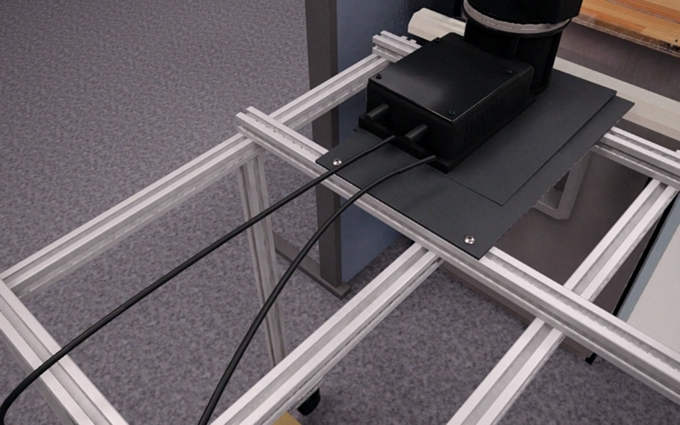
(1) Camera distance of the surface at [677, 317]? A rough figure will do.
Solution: 90 cm
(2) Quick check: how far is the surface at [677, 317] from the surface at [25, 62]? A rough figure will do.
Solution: 179 cm
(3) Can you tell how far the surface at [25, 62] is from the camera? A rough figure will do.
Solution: 180 cm
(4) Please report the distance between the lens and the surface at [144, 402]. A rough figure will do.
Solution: 101 cm
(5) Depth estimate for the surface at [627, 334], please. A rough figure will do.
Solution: 39 cm
